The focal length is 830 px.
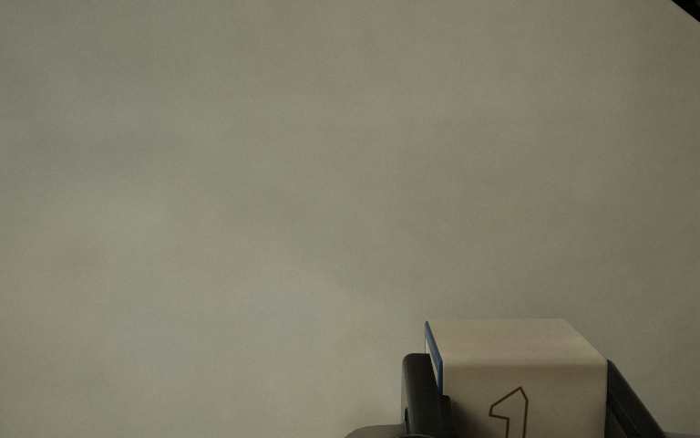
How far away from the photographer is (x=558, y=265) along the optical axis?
0.852 feet

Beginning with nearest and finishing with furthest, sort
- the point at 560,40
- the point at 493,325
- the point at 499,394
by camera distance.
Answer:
the point at 499,394 → the point at 493,325 → the point at 560,40

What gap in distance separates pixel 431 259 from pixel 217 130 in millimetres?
77

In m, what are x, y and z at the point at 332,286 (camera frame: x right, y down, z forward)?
(-0.006, 0.021, 0.261)

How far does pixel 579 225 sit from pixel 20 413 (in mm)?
187

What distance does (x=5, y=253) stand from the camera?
0.850ft

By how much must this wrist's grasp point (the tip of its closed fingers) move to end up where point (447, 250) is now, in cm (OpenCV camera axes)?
(-0.1, -2.7, 8.9)

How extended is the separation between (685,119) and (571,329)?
11.6 cm

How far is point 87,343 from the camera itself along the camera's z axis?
0.264m

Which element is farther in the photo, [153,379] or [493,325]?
[153,379]

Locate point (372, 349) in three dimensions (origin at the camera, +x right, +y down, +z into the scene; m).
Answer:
(0.007, 0.041, 0.265)

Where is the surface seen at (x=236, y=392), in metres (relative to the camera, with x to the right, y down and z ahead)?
(-0.036, 0.056, 0.267)

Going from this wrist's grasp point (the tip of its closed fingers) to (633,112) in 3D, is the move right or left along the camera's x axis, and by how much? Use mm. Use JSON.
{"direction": "right", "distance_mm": 54}

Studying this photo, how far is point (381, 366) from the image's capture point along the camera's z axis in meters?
0.266

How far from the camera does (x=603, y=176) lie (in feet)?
0.835

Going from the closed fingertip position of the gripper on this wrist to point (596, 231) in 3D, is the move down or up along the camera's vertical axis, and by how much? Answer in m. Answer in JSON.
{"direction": "up", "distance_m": 0.033}

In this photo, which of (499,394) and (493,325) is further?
(493,325)

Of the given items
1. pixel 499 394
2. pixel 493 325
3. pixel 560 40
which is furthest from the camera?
pixel 560 40

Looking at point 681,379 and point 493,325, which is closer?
point 493,325

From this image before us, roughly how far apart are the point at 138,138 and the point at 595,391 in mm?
160

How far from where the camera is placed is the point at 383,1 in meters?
0.245

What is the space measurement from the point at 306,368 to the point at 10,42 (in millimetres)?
134

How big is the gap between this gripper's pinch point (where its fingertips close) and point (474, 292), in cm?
9.3

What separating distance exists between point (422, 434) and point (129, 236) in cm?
15.1

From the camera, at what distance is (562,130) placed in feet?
0.827

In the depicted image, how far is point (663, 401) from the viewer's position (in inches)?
10.54

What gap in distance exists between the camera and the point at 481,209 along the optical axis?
0.841 ft
